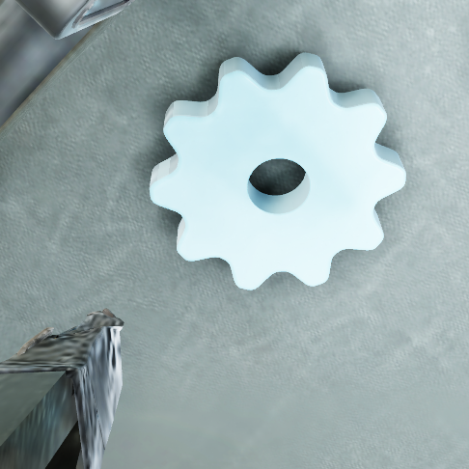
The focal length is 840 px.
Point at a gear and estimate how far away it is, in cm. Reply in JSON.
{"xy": [221, 189], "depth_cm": 17.5}
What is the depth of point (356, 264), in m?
0.196
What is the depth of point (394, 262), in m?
0.196
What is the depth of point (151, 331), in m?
0.204
